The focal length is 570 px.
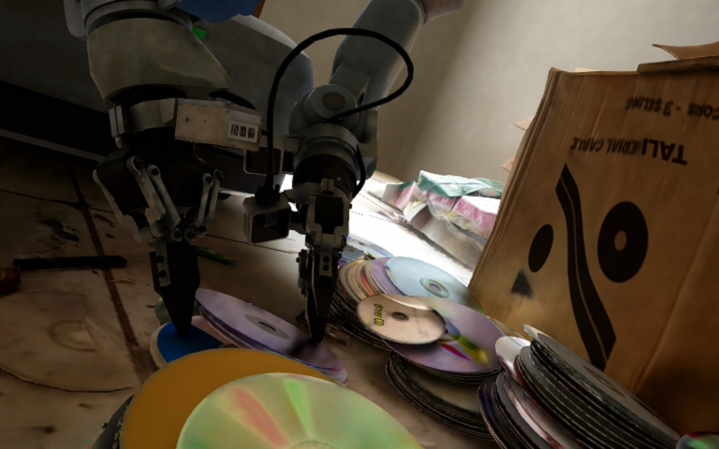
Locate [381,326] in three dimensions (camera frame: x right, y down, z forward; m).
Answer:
(0.019, 0.086, 0.478)

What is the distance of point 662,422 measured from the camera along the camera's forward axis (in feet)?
1.40

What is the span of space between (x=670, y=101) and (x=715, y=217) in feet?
0.38

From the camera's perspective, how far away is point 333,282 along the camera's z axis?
0.47 metres

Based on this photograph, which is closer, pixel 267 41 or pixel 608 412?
pixel 608 412

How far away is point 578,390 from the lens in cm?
38.5

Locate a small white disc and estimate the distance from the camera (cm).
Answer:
[374,312], 49.7 cm

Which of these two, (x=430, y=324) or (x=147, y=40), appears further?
(x=430, y=324)

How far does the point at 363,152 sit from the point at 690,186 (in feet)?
1.05

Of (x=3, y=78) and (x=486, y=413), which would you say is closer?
(x=486, y=413)

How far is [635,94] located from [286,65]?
336mm

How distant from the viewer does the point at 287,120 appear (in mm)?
743

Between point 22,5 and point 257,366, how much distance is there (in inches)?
18.27

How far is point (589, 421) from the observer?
1.267ft

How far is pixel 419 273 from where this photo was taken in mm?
643

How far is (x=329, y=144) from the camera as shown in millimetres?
606

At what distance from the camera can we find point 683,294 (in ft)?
1.56

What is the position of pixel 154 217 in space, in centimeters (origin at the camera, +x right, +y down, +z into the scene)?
(-13.3, -0.5, 37.1)
